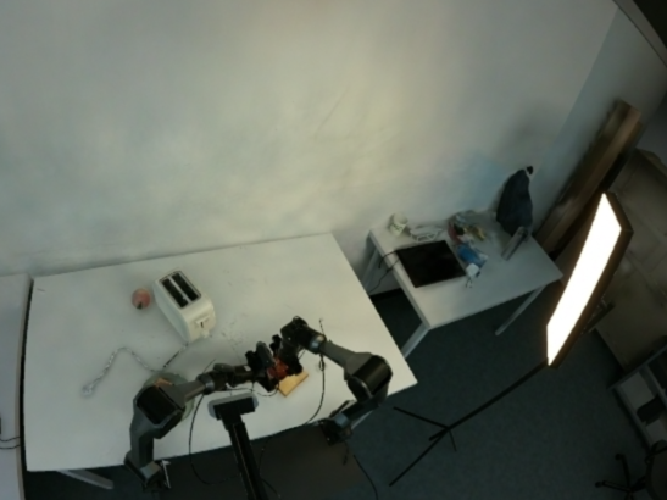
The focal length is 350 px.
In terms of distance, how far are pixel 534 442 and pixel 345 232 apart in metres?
1.889

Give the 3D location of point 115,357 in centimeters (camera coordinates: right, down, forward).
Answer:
(-74.0, 37.7, 101.6)

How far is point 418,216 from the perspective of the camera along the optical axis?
190.3 centimetres

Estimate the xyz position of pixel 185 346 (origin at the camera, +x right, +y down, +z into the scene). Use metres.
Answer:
(-0.505, 0.339, 1.121)

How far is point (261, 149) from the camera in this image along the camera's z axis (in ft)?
3.918

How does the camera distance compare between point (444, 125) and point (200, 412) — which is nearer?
point (200, 412)

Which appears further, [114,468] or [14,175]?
[114,468]

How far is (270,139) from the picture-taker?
46.40 inches

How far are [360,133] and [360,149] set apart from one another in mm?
77

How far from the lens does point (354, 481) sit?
945 millimetres

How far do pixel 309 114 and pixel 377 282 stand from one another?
52.87 inches

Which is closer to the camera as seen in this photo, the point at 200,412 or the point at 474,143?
the point at 200,412

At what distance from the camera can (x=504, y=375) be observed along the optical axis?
2215mm

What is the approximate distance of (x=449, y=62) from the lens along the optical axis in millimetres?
1212

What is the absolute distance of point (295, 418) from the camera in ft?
3.451

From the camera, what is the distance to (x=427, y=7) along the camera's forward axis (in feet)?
3.273

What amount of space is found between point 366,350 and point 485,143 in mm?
1202
